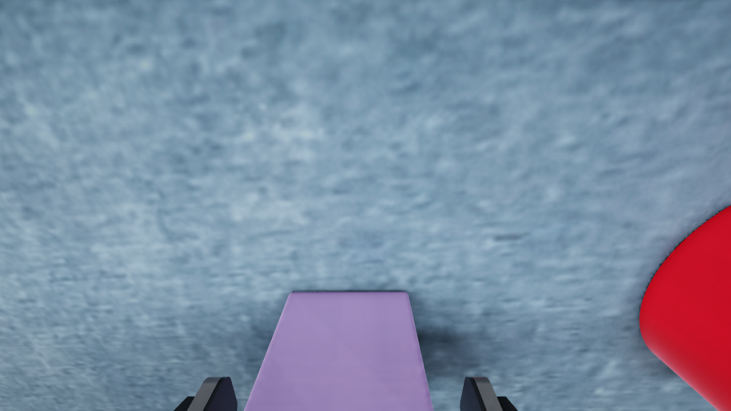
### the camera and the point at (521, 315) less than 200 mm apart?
yes

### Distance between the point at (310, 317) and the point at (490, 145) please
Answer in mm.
88

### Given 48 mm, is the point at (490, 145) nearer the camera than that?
no

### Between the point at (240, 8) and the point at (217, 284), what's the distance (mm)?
99

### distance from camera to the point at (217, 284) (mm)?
111

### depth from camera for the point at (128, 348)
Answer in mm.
125

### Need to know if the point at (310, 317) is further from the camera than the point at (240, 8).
yes

